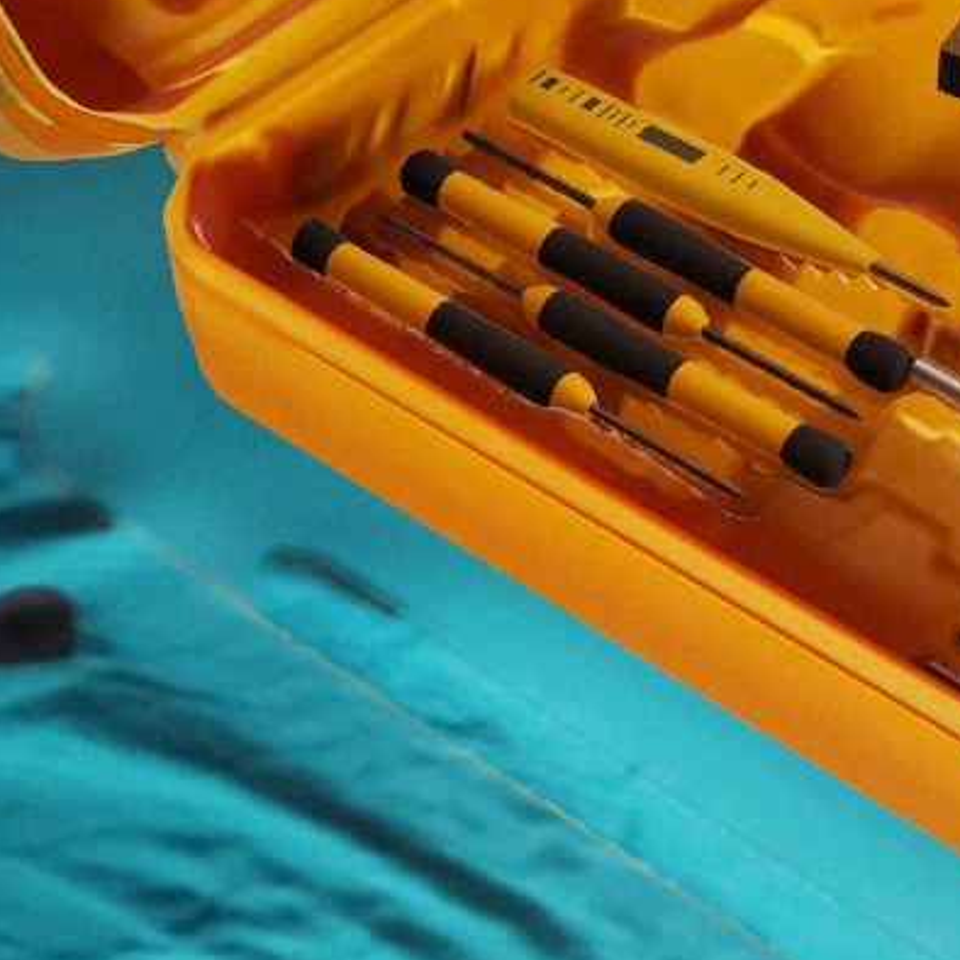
| depth of the small precision screwdriver at [607, 342] | 31.8 in. |
| the yellow voltage tester at [556, 103] grasp width | 0.6 in. |
| Euclidean the small precision screwdriver at [607, 342]–the yellow voltage tester at [556, 103] | 3.1 in. |
